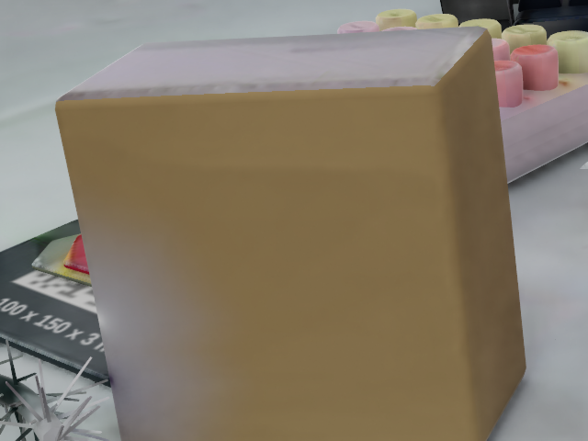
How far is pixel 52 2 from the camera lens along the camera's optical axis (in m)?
0.93

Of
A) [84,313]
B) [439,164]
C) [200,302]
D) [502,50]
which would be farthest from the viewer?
[502,50]

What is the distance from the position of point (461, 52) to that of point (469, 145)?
0.86 inches

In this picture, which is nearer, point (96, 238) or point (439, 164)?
point (439, 164)

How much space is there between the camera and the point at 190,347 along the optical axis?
43.4cm

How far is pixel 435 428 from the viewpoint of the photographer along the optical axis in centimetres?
42.5

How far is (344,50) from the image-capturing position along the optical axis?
0.42 metres

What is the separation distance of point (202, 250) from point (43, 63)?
16.23 inches

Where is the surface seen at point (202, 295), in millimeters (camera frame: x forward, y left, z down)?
(427, 22, 18)

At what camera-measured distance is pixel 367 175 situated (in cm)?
40.3

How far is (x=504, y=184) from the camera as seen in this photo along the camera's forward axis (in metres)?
0.44

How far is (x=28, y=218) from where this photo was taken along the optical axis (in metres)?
0.63

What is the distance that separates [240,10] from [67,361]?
0.39 m

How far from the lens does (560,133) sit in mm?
600

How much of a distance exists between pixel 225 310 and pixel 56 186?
24.1 centimetres

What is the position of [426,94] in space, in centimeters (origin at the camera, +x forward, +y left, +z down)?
(39.2, -3.0, -2.8)

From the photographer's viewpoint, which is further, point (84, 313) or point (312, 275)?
point (84, 313)

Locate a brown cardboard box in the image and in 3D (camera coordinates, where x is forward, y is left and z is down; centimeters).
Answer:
(364,269), at (41.3, -1.7, 1.2)
